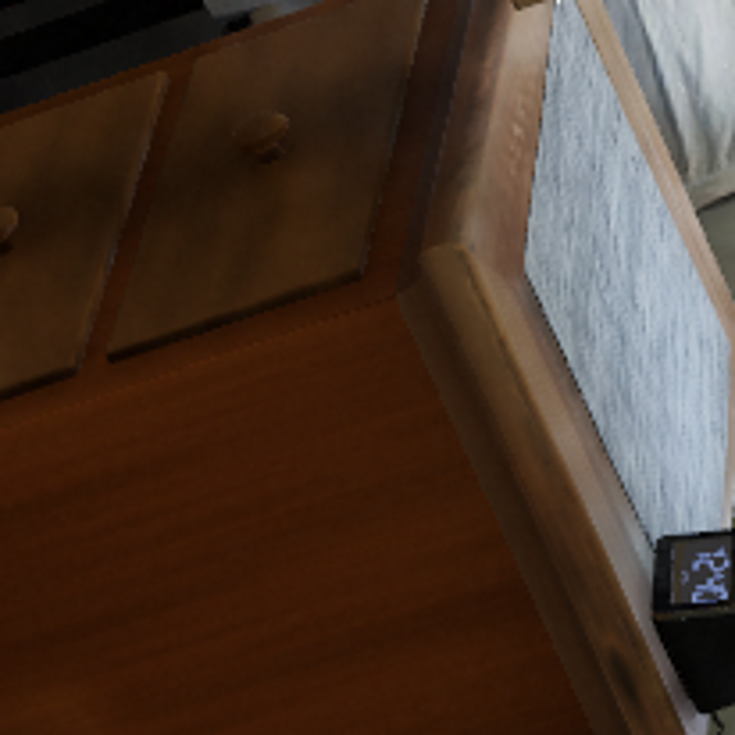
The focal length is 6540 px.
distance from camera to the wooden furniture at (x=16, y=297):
14.6 ft.
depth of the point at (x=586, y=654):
14.1 ft.
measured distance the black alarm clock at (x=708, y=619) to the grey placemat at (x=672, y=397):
1.0 ft.
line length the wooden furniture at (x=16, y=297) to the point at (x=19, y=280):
0.1 ft.
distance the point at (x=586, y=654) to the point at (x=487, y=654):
0.2 ft.
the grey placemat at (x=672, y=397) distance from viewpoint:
14.9 ft.
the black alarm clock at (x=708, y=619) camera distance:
14.0 ft.
